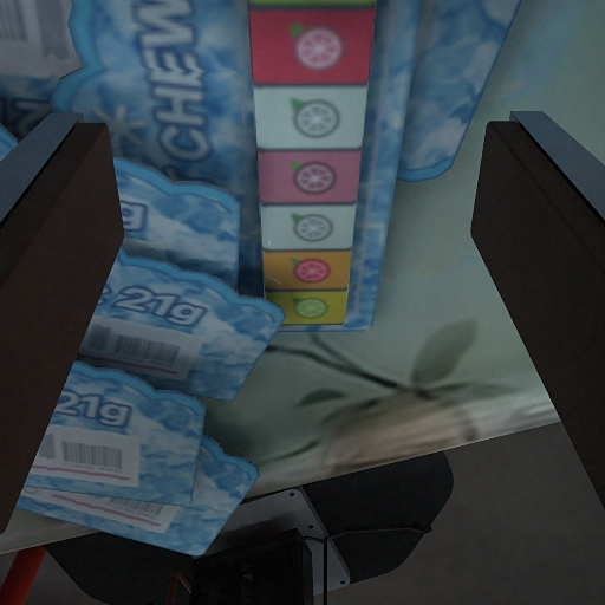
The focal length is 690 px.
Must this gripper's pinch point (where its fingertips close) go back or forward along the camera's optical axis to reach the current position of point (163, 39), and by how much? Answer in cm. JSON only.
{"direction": "forward", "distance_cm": 5.9}

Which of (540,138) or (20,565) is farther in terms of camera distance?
(20,565)

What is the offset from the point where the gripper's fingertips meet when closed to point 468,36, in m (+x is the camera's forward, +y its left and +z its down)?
(0.068, -0.037, -0.044)

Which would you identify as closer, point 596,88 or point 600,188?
point 600,188

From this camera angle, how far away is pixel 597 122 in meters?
0.198

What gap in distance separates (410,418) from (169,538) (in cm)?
10.5

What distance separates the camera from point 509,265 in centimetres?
7.2

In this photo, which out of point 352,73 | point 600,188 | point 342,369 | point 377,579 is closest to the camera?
point 600,188

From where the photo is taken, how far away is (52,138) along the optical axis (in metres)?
0.073

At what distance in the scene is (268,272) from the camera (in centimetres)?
19.4

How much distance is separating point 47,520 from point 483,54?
0.230m

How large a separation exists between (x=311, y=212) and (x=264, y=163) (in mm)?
20

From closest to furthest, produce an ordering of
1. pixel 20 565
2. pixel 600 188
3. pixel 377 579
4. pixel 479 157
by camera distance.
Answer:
pixel 600 188
pixel 479 157
pixel 20 565
pixel 377 579

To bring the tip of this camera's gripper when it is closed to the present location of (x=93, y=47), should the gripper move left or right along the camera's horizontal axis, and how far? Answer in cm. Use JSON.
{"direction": "left", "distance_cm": 4.3}

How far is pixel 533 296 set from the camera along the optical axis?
0.215 ft

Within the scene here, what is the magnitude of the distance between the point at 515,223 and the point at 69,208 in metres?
0.044

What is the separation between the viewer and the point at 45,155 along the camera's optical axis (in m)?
0.069

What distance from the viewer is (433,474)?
84.0 cm

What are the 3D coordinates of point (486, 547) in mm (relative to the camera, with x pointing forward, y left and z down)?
(1359, -362, 483)

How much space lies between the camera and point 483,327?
0.757ft

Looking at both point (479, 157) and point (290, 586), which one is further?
point (290, 586)

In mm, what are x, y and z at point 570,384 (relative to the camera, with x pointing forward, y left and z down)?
(57, -22, 7)

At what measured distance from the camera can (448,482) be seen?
2.780 feet

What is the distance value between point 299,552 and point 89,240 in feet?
2.589

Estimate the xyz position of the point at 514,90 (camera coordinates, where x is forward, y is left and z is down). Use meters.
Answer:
(0.193, -0.059, -0.059)

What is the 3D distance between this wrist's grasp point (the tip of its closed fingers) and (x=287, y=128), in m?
0.075

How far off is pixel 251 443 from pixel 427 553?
4.020 ft
